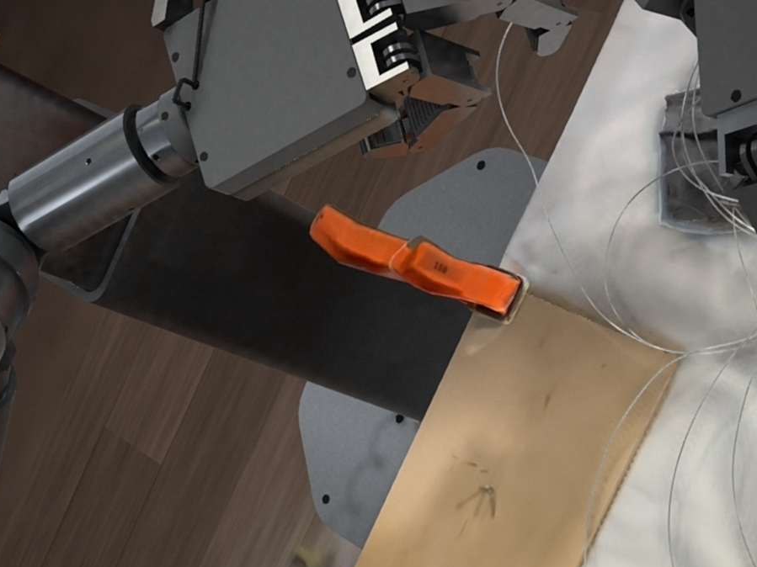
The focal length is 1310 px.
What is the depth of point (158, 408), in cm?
245.4
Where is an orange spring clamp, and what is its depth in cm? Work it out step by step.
Position in the image: (353, 238)
Edge pixels: (410, 283), (426, 238)
Apparent size = sqrt((426 - 410)^2 + (283 - 238)^2) = 48 px
Physical size: about 3.2 cm
Depth = focal length * physical size / apparent size = 1310 * 3.2 / 48 = 87.3 cm
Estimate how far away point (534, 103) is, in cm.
207.5
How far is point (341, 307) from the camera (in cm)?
118.2
